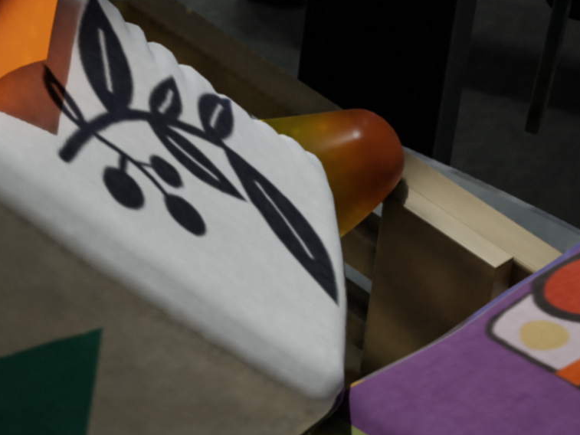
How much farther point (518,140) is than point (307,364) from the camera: 149 centimeters.
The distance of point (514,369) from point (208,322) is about 6 centimeters.
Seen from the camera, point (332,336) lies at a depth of 40 centimeters.
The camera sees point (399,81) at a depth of 98 centimeters.
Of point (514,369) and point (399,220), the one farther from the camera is point (399,220).
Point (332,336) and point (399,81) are 59 centimeters apart.
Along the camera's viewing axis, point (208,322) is 38 centimeters out.
